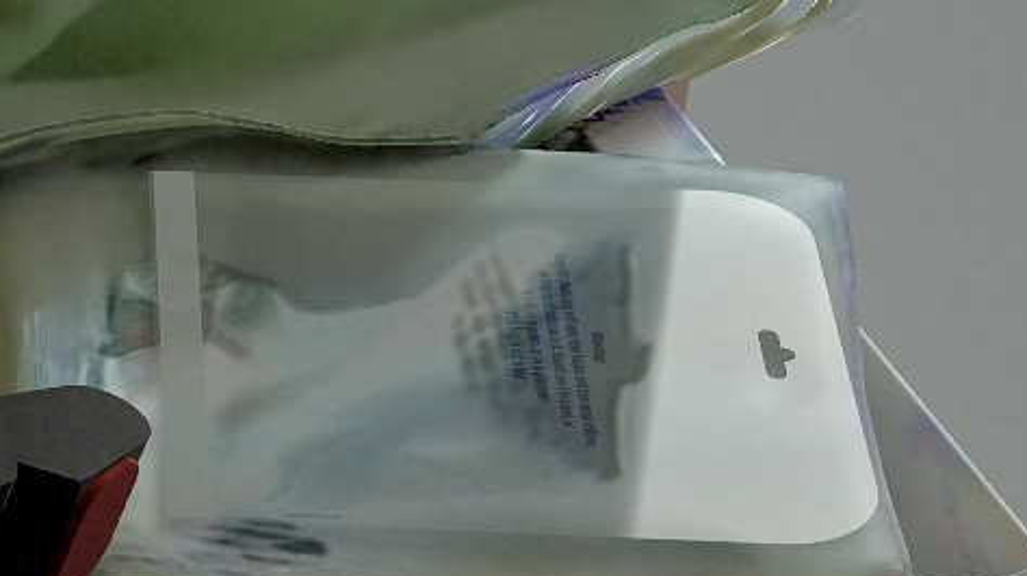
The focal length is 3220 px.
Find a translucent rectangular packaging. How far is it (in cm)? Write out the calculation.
Location: (601, 347)
Endpoints: (156, 346), (846, 370)
Apparent size = √((846 - 156)² + (370 - 346)²) = 690 px
Real size ≈ 19.0 cm
Distance = focal length · real size / apparent size = 3220 · 19.0 / 690 = 88.7 cm
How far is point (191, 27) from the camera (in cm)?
97.9
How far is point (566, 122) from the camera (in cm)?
104.2
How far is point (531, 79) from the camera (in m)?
1.001
